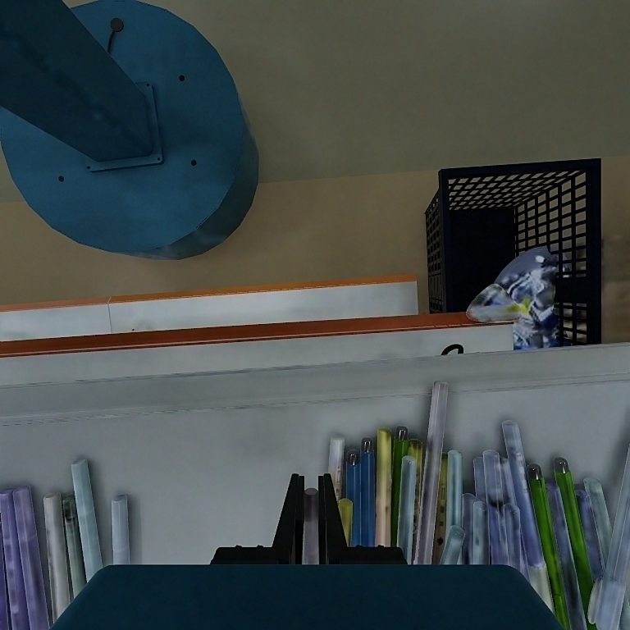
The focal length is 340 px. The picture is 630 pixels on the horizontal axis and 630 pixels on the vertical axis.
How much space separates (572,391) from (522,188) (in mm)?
867

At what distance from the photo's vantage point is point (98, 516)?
230 mm

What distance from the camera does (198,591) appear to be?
100 mm

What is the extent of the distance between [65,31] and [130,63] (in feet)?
0.98

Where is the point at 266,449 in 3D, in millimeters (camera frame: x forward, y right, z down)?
(227, -32, 89)

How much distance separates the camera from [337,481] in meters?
0.22

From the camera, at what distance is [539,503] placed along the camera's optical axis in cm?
22.0

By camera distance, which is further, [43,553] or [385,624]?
[43,553]

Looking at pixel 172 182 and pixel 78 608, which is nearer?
pixel 78 608

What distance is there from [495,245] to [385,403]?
1028 millimetres

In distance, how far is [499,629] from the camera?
3.48 inches

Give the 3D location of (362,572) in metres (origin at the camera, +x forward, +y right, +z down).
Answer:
(0.107, 0.015, 0.081)

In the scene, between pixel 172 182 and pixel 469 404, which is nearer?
pixel 469 404

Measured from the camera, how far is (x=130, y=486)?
9.00 inches

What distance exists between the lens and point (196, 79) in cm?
77.2

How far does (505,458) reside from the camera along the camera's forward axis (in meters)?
0.22

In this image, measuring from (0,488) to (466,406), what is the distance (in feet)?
1.03
